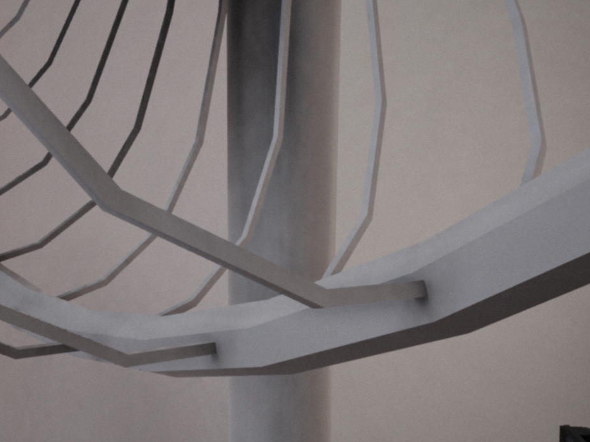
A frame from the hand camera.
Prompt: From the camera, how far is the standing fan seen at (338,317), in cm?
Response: 7.0 centimeters.

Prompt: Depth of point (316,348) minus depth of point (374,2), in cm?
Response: -5.5 centimeters.

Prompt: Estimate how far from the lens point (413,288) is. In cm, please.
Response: 6.0 centimeters.

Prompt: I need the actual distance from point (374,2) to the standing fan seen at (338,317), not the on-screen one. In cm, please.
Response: 8.0 centimeters.

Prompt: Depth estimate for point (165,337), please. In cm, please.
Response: 9.5 centimeters.

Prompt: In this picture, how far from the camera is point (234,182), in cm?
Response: 18.0 centimeters.

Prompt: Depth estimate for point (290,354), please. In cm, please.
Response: 7.7 centimeters.

